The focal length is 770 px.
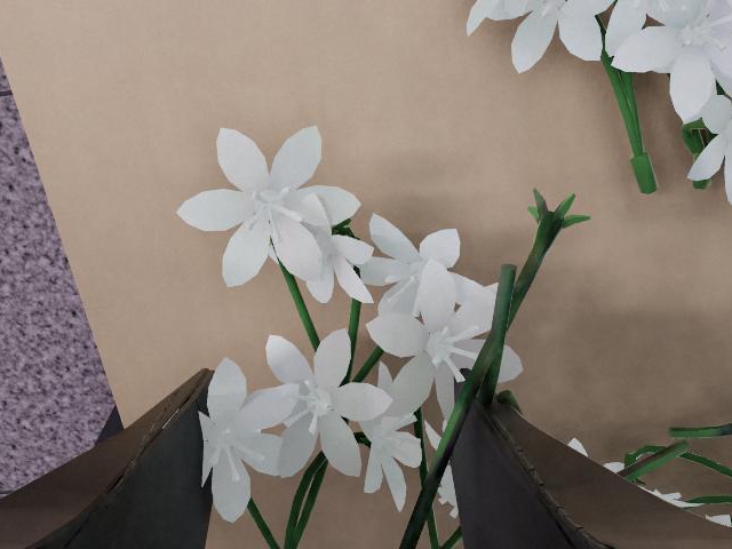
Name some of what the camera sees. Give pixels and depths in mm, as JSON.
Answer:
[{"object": "white flower sprigs", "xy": [296, 153], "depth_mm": 129}]

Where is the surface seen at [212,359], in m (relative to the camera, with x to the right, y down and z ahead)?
(-0.040, 0.022, 0.198)

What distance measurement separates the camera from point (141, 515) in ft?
0.323

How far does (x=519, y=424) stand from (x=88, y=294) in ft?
0.405

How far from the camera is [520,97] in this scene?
0.167 m

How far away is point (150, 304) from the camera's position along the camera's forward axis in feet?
0.628

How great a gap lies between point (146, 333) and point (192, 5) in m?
0.082

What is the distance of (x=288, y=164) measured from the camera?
13.0cm

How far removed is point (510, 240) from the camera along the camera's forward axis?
18.2 centimetres

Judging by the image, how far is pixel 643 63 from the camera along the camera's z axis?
0.443 feet

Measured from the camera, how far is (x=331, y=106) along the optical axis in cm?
16.9

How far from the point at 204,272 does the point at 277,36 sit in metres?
0.060

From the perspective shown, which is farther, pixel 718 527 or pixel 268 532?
pixel 268 532

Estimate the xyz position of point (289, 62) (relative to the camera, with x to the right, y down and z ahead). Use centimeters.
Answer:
(-1.6, -4.6, 16.4)

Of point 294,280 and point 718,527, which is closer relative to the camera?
point 718,527

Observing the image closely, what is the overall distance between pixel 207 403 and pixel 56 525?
0.171 ft

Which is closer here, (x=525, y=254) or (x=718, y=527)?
(x=718, y=527)

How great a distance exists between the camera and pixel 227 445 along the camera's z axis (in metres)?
0.133
